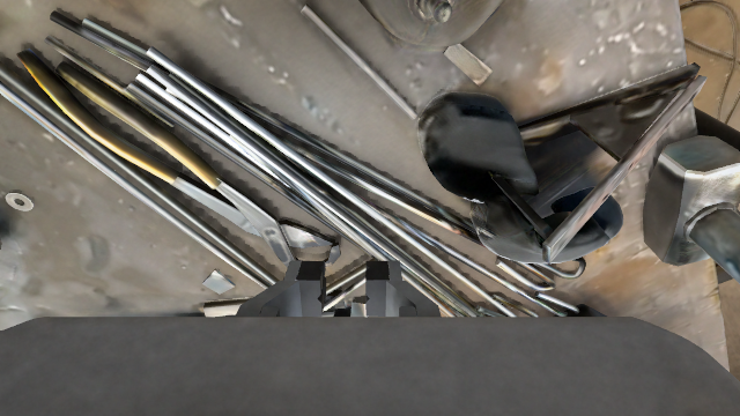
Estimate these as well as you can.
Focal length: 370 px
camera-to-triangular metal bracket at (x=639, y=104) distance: 0.25 metres
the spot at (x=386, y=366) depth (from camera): 0.09 metres
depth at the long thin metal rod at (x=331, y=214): 0.30 metres
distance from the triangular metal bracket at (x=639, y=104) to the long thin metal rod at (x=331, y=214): 0.23 metres
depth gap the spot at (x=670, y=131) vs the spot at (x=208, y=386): 0.19 metres
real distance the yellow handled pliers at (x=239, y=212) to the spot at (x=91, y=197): 0.11 metres
